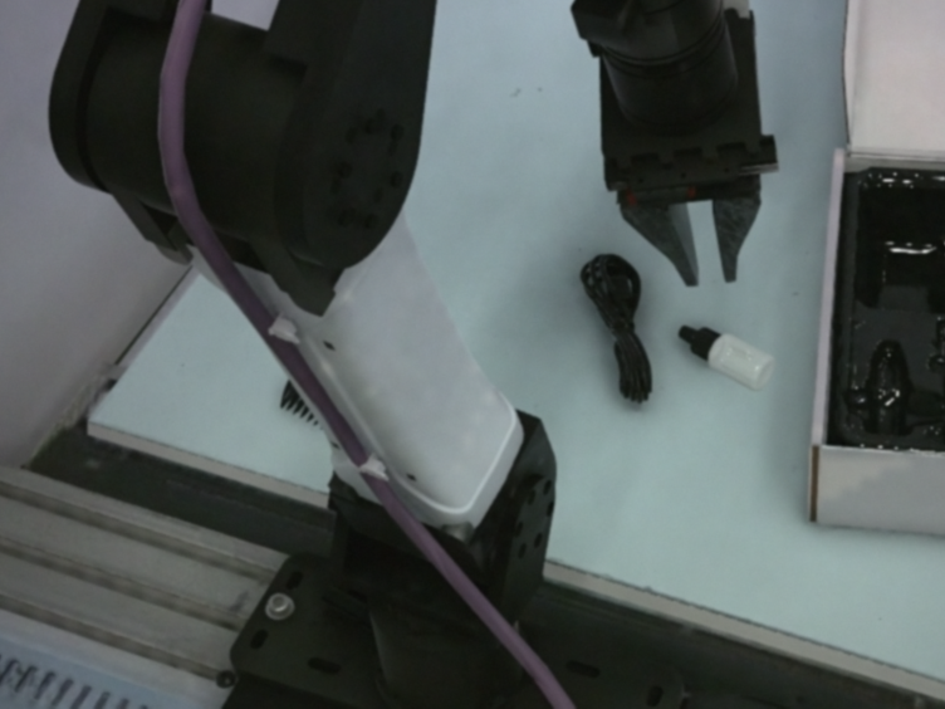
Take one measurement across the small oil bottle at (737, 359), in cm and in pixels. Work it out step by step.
Physical size ≈ 3.5 cm
Edges: (712, 346), (771, 378)
Size in pixels = √((771 - 712)² + (378 - 346)²) = 67 px
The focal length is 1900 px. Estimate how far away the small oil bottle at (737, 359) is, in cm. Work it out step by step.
Depth = focal length × physical size / size in pixels = 1900 × 3.5 / 67 = 99.3 cm
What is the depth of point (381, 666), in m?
0.84
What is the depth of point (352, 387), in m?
0.65
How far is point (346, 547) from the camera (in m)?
0.80
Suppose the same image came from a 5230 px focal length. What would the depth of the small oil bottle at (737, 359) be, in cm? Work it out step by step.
Depth = focal length × physical size / size in pixels = 5230 × 3.5 / 67 = 273.2 cm
